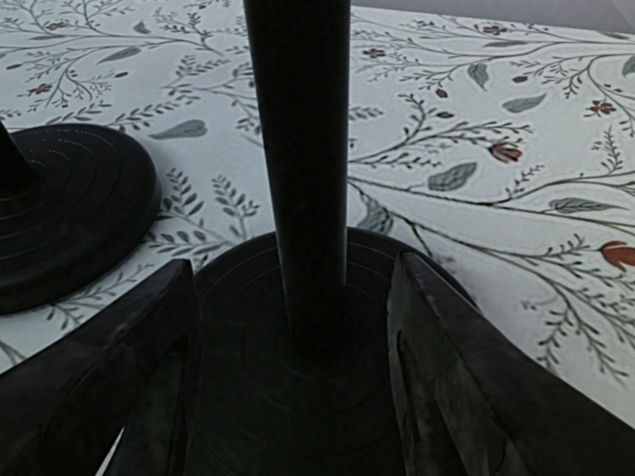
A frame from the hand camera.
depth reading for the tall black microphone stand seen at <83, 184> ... 19.3 centimeters
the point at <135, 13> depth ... 37.5 centimeters
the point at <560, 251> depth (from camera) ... 18.5 centimeters
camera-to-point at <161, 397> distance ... 7.5 centimeters
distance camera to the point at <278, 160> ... 8.1 centimeters
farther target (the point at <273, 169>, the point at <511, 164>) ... the point at <511, 164>
